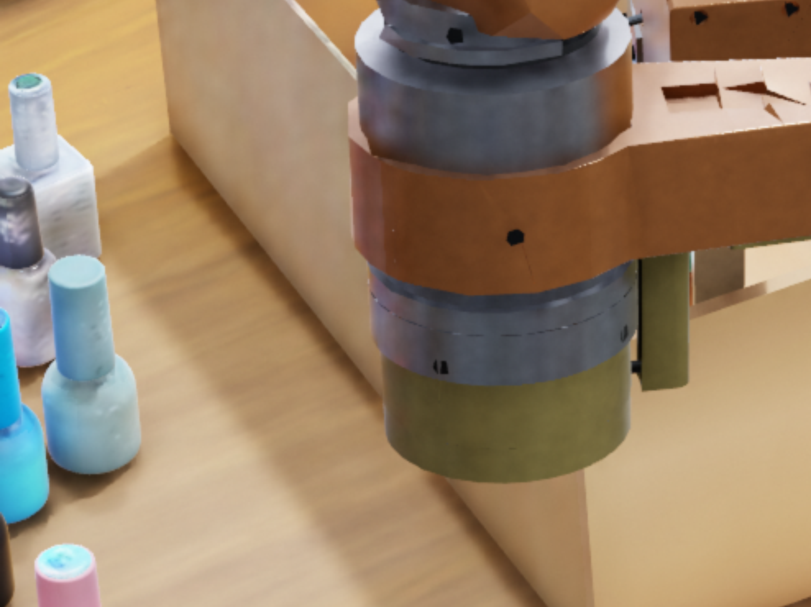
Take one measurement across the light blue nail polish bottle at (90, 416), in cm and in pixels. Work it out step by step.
True size ≈ 3.1 cm
Edge pixels: (44, 421), (137, 411)
Size in the image = sqrt((137 - 44)^2 + (421 - 411)^2) = 94 px
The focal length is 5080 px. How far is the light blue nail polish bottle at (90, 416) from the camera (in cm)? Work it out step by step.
Depth = focal length * true size / size in the image = 5080 * 3.1 / 94 = 167.5 cm
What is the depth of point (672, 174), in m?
1.165
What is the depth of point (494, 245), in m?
1.153
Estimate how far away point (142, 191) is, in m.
1.832
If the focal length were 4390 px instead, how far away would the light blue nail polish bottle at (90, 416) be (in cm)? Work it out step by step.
Depth = focal length * true size / size in the image = 4390 * 3.1 / 94 = 144.8 cm
